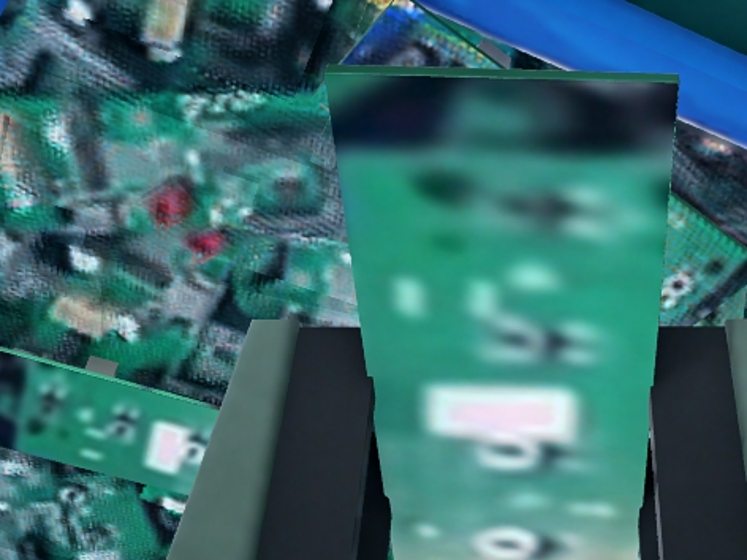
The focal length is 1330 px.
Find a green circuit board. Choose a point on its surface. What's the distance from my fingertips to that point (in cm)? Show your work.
Where the fingertips would meet: pixel (513, 411), depth ~ 13.1 cm
Green circuit board: pixel (516, 208), depth ~ 10.5 cm
Ahead = object depth - fingertip depth = 10.5 - 13.1 = -2.6 cm
Right of the fingertips ~ 0.1 cm
Down from the fingertips ~ -1.8 cm
Straight-line distance = sqrt(ahead**2 + right**2 + down**2) = sqrt((-2.6)**2 + 0.1**2 + (-1.8)**2) = 3.2 cm
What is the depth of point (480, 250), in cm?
10.8
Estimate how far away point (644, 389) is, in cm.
12.0
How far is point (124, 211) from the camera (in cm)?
25.4
